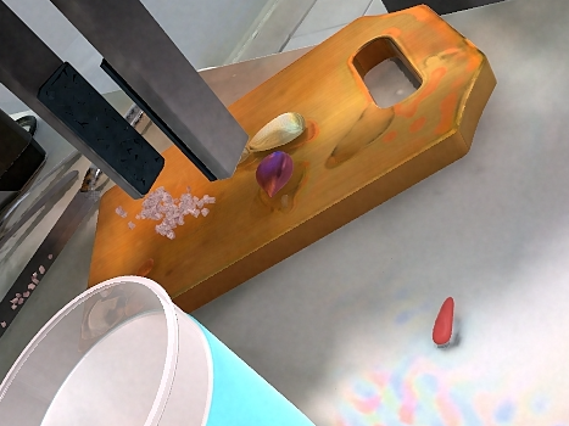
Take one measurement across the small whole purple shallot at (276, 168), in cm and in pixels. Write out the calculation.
Physical size ≈ 1.9 cm
Opposite edges: (260, 186), (289, 156)
Size in pixels = √((289 − 260)² + (186 − 156)²) = 42 px
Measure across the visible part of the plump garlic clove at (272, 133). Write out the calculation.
Physical size ≈ 3.3 cm
Opposite edges: (248, 146), (304, 119)
Size in pixels = √((304 − 248)² + (146 − 119)²) = 62 px
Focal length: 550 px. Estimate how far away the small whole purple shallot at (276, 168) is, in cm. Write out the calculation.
Depth = focal length × physical size ÷ size in pixels = 550 × 1.9 ÷ 42 = 24.9 cm
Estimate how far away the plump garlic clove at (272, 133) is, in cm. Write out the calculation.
Depth = focal length × physical size ÷ size in pixels = 550 × 3.3 ÷ 62 = 29.3 cm
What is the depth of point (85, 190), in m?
0.41
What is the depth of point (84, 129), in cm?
19.0
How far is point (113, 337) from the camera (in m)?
0.17
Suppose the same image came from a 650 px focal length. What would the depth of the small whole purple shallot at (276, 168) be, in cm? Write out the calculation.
Depth = focal length × physical size ÷ size in pixels = 650 × 1.9 ÷ 42 = 29.4 cm
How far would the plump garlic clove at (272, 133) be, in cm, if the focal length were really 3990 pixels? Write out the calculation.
Depth = focal length × physical size ÷ size in pixels = 3990 × 3.3 ÷ 62 = 212.4 cm
